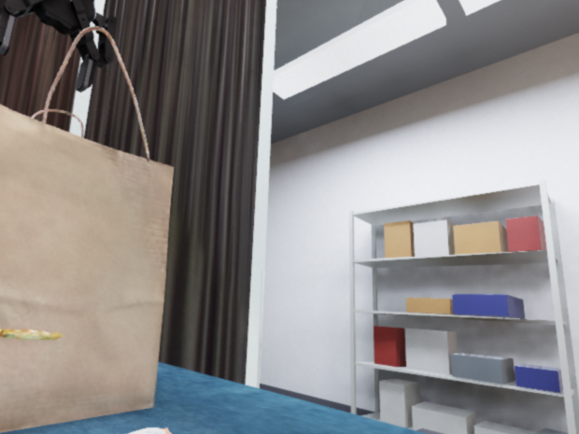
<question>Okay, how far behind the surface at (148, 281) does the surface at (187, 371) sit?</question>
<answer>Around 241 mm</answer>
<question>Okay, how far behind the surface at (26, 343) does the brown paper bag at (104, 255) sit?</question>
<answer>Around 72 mm</answer>
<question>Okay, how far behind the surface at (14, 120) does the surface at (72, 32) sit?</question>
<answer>Around 141 mm</answer>
